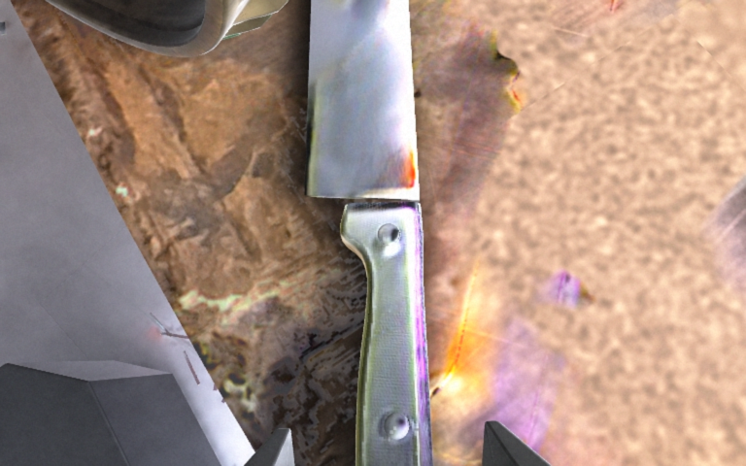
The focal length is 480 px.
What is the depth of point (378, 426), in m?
0.11
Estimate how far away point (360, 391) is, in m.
0.12
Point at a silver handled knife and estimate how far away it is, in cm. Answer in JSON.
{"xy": [346, 41], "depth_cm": 14.6}
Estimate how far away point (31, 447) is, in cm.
45.8
